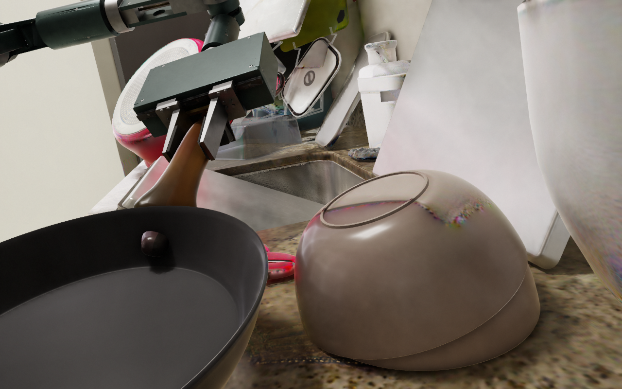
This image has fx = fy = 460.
1. What depth does the camera see the point at (216,39) at? Report lengths in millimetres. Reply in plain English.
The camera is 562mm from the point at (216,39).
2. How much farther off is the white lid located at (306,90) than the beige bowl located at (406,291)? Report lengths in millimetres. Reply in plain English.
The white lid located at (306,90) is farther by 827mm.
3. Please verify whether the lens is less than 1300mm from the point at (440,83).
yes
4. Is the point at (360,262) out past 100mm from the camera?
yes
5. Need the closer of the point at (249,60) and the point at (390,224) to the camera. Reply in plain English.
That would be the point at (390,224).
6. How far does the camera sit from the point at (99,28)? Report lengths in millimetres. Reply in plain English.
622mm.
7. From where this photo was taken, how far away is the point at (414,174)? Report lengths in millimetres. Reply in plain English.
Estimated at 288mm.
8. Using depth, how far is the white lid located at (306,90) from the beige bowl located at (406,291)? Report lengths in millimetres. Reply in plain English.
About 877mm.
